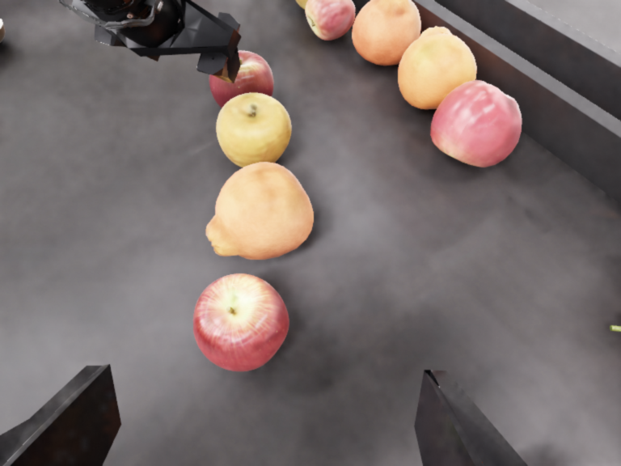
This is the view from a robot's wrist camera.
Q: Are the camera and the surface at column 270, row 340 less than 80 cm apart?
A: yes
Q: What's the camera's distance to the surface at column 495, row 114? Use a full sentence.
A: The estimated depth of the surface at column 495, row 114 from the camera is 46.8 cm.
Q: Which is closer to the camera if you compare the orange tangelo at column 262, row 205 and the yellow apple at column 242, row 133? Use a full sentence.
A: In the depth comparison of the orange tangelo at column 262, row 205 and the yellow apple at column 242, row 133, the closer one is the orange tangelo.
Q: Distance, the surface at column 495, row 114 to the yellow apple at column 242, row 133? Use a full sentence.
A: The distance separating the surface at column 495, row 114 and the yellow apple at column 242, row 133 is roughly 26.5 cm.
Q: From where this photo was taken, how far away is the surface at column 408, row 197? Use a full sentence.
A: The depth of the surface at column 408, row 197 is 51.6 cm.
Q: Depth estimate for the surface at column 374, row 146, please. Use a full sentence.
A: Looking through the camera, the surface at column 374, row 146 is about 56.3 cm away.
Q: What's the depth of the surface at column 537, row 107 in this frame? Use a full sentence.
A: The distance from the camera to the surface at column 537, row 107 is 55.4 cm.
